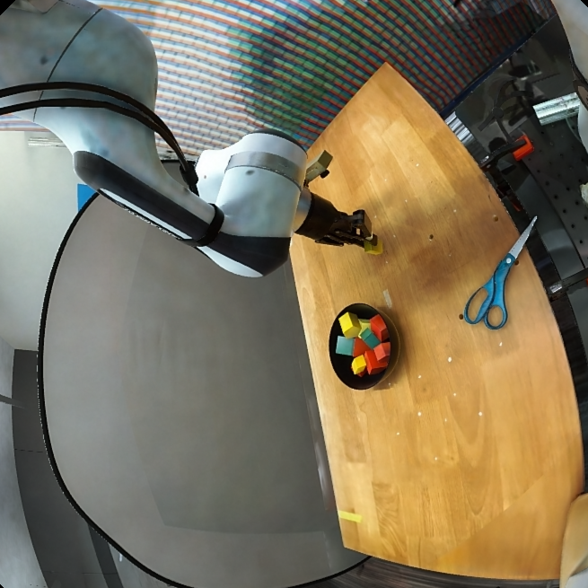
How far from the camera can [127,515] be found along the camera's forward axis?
56.4 centimetres

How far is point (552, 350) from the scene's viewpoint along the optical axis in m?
0.280

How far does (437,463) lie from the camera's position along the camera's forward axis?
16.17 inches

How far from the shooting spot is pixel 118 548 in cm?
48.9

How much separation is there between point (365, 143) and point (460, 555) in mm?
953

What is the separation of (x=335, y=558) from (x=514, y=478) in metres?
0.966

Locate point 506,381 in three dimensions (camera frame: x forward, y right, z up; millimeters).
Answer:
(337, 328, -134)

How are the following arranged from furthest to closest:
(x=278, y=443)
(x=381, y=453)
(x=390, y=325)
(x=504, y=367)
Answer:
(x=278, y=443)
(x=381, y=453)
(x=390, y=325)
(x=504, y=367)

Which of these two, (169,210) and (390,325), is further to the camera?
(390,325)

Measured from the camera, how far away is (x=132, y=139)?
0.540 feet

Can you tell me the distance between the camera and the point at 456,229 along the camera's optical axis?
0.438m

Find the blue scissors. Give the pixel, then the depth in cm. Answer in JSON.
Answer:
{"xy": [510, 259], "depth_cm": 34.3}

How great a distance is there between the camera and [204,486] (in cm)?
72.9

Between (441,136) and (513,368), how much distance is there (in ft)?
1.480

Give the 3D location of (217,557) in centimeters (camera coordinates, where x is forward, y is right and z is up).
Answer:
(62.8, -25.8, -86.9)

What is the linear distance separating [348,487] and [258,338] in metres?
0.611

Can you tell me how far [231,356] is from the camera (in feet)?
3.137

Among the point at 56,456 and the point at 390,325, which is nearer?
the point at 390,325
